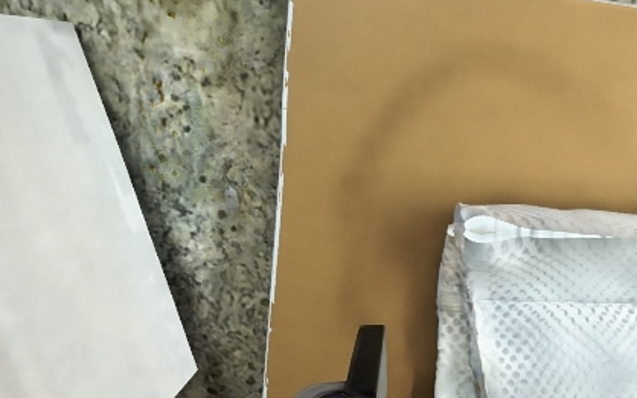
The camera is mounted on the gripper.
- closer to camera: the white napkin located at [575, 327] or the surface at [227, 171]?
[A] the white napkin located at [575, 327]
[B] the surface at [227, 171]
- A
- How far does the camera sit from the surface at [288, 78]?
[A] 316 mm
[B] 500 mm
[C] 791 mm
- A
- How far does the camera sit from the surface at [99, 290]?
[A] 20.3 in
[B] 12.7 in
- B
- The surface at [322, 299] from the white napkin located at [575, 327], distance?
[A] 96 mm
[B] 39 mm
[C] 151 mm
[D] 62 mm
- C
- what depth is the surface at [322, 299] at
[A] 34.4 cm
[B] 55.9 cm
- A
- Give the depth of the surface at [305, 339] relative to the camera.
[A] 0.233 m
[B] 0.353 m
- B
